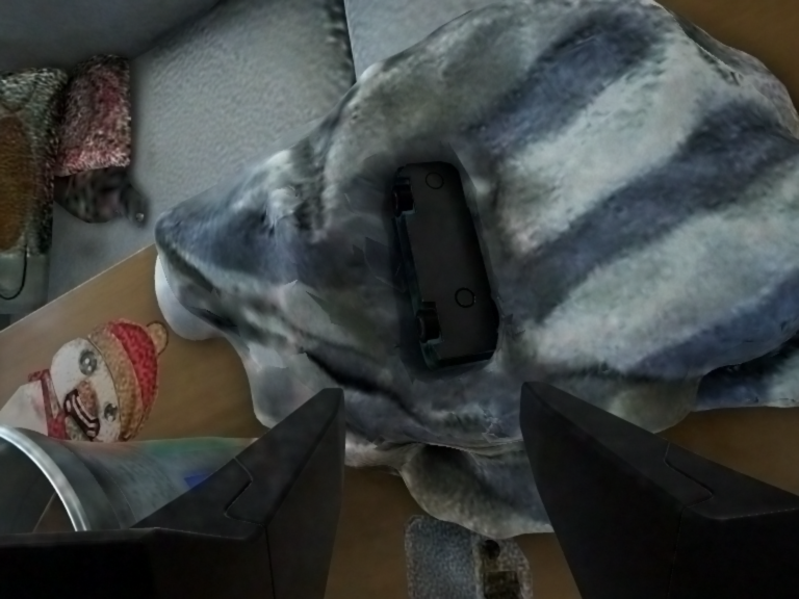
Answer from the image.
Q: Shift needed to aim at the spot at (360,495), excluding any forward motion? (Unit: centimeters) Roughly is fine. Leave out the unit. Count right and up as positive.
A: -2, -9
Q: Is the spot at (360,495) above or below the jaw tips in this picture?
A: Below.
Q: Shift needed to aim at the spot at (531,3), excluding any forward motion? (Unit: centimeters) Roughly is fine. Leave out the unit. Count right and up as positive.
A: 4, 9
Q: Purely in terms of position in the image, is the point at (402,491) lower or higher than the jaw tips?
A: Lower.
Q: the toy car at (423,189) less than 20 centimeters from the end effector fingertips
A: Yes.
